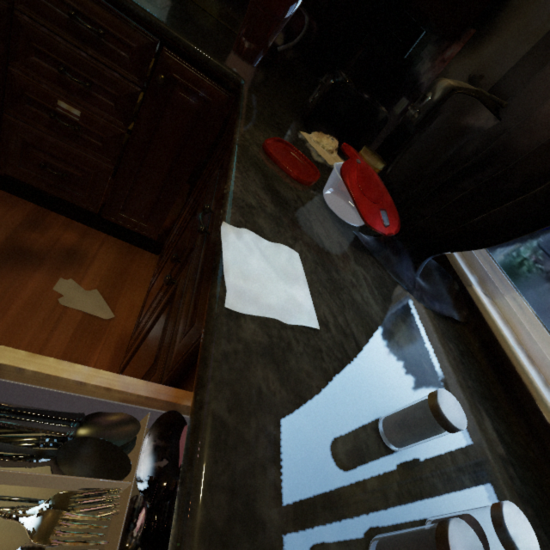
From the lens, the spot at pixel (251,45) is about 45.7 in away.
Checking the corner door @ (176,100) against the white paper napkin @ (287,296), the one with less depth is the white paper napkin.
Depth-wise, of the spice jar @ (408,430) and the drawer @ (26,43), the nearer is the spice jar.
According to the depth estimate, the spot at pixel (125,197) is 52.5 in from the camera.
